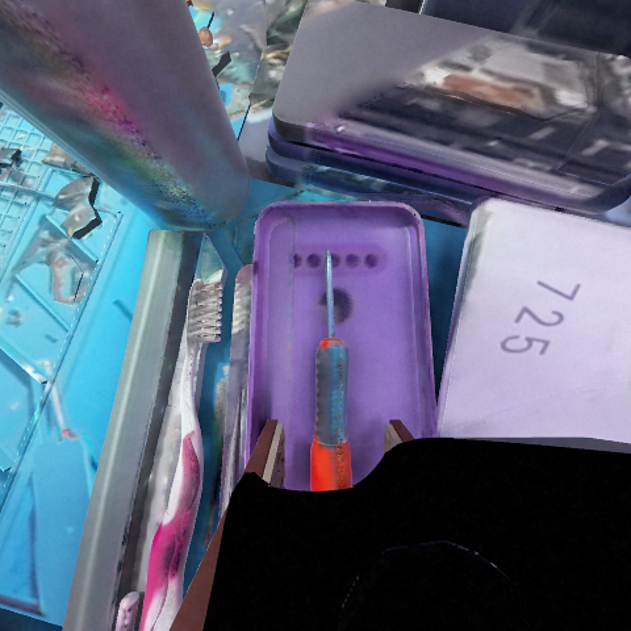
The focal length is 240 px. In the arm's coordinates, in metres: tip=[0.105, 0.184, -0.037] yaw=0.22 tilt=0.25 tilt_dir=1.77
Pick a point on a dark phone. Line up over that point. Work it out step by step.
Dark phone: pixel (448, 124)
Spot straight below the gripper: (331, 441)
Offset right in the image ≈ 0.046 m
Offset up in the image ≈ 0.125 m
Image right, in the arm's axes = (cos(yaw), sin(yaw)) = (cos(0.22), sin(0.22)) = (0.976, 0.218)
Image up, in the arm's axes = (-sin(yaw), cos(yaw)) = (-0.218, 0.976)
Move = offset right · image right + offset up · image up = 0.046 · (0.976, 0.218) + 0.125 · (-0.218, 0.976) = (0.018, 0.132) m
New position = tip + move = (0.105, 0.184) + (0.018, 0.132) = (0.123, 0.316) m
Length of the move = √(0.018² + 0.132²) = 0.133 m
Lined up before moving (within 0.02 m)? 0.133 ≥ 0.02, so no
